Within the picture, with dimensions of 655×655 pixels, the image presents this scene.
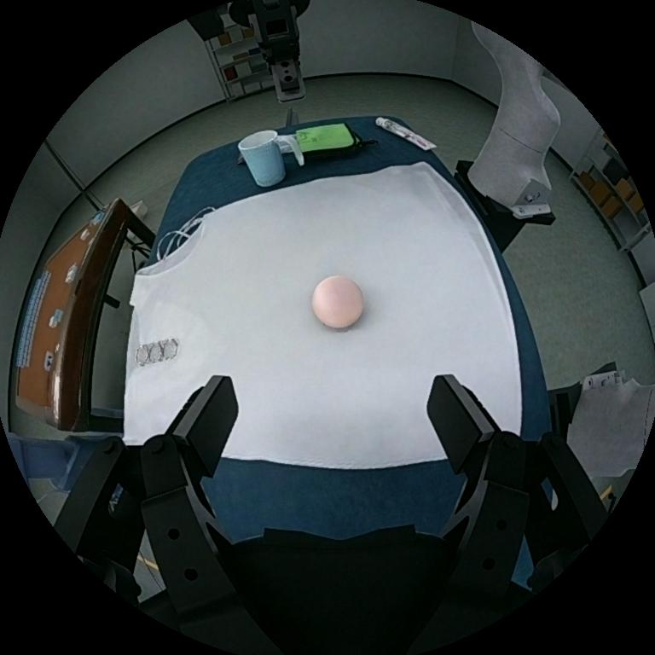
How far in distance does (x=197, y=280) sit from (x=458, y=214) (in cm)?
47.3

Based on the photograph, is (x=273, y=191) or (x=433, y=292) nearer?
(x=433, y=292)

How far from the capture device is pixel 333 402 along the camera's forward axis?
10.57 inches

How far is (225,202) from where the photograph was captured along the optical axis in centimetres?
41.3

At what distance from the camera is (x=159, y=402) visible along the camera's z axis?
28.9cm

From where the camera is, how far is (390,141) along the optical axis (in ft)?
1.444

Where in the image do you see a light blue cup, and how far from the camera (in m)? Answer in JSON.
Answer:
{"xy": [263, 150], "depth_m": 0.323}

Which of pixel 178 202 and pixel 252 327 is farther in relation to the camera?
pixel 178 202

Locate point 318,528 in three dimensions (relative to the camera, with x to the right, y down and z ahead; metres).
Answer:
(-0.011, 0.253, 0.218)

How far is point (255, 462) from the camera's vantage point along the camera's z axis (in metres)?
0.254

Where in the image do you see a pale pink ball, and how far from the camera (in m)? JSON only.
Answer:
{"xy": [333, 299], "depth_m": 0.247}

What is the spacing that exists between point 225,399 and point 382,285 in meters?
0.269

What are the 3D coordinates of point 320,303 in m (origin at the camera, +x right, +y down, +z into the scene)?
(-0.008, -0.027, 0.255)

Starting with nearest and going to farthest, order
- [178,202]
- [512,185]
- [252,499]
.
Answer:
[252,499], [512,185], [178,202]

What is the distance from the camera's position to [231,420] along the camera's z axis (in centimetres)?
8.7

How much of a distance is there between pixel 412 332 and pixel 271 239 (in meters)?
0.260

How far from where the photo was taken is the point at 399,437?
0.809ft

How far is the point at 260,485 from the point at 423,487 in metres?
0.204

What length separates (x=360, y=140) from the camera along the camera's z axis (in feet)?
1.399
